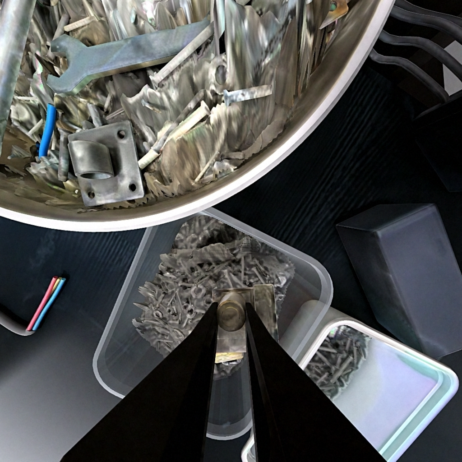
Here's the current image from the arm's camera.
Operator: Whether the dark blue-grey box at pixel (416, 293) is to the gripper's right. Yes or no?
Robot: yes
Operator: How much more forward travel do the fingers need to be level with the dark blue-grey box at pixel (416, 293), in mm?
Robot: roughly 27 millimeters
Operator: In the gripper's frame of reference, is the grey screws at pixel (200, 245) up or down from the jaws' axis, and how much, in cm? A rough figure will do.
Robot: 1 centimeter up
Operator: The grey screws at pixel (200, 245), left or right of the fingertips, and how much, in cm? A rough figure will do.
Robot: 3 centimeters to the left
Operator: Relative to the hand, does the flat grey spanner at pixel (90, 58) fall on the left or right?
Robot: left
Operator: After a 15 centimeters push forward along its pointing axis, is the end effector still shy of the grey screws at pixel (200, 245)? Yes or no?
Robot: no
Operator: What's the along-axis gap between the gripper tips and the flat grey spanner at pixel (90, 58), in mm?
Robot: roughly 14 millimeters
